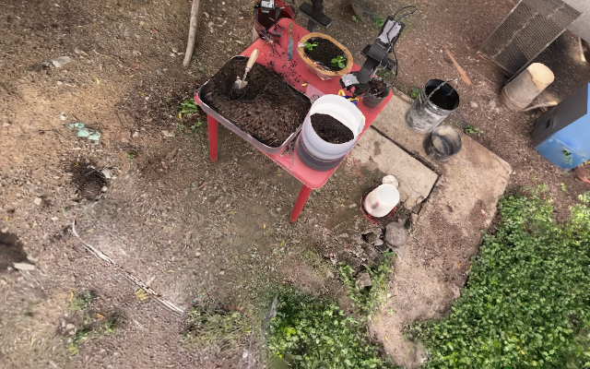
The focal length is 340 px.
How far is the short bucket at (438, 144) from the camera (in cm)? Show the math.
Actual span ~ 29.1 cm
Opposite edges: (430, 156), (456, 130)
Span in pixels = sqrt((456 - 430)**2 + (156 - 130)**2) = 37 px
Distance from the camera = focal length * actual span / span in pixels = 340 * 29.1 / 37 = 267.4 cm
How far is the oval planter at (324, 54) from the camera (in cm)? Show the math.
Actual span ~ 21.6 cm
Opposite edges: (312, 72), (335, 40)
Span in pixels = sqrt((335 - 312)**2 + (72 - 40)**2) = 39 px
Distance from the camera = focal length * actual span / span in pixels = 340 * 21.6 / 39 = 188.3 cm
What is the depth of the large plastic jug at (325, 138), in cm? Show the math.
Actual span ~ 35.5 cm
Opposite edges: (309, 168), (347, 98)
Span in pixels = sqrt((347 - 309)**2 + (168 - 98)**2) = 80 px
Distance from the camera = focal length * actual span / span in pixels = 340 * 35.5 / 80 = 150.9 cm
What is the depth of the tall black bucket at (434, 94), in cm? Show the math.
Actual span ~ 25.5 cm
Opposite edges: (421, 91), (446, 116)
Span in pixels = sqrt((446 - 421)**2 + (116 - 91)**2) = 35 px
Distance from the camera = focal length * actual span / span in pixels = 340 * 25.5 / 35 = 247.7 cm
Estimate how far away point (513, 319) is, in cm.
232.9
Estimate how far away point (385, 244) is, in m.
2.296
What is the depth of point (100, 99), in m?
2.395
